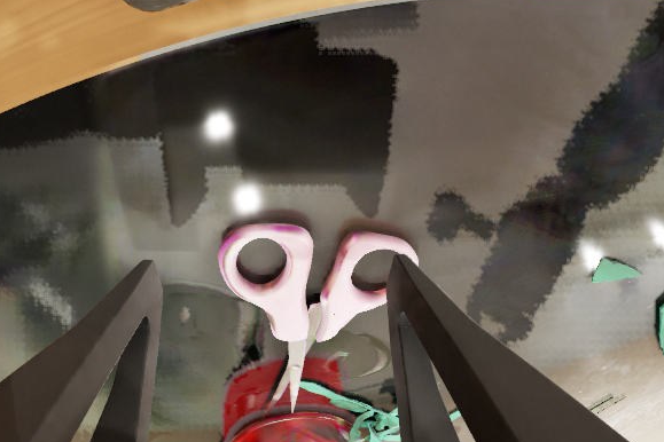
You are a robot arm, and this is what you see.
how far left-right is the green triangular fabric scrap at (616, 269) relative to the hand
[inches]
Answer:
5.3 right
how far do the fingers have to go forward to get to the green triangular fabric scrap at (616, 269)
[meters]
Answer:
0.014
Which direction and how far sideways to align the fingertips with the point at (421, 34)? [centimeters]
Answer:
3.5 right
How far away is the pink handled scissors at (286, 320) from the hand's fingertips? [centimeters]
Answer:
3.1
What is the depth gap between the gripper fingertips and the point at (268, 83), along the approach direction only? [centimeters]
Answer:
2.0
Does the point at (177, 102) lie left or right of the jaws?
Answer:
left
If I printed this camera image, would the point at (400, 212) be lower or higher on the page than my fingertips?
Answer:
higher
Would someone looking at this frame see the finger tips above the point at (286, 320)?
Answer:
yes
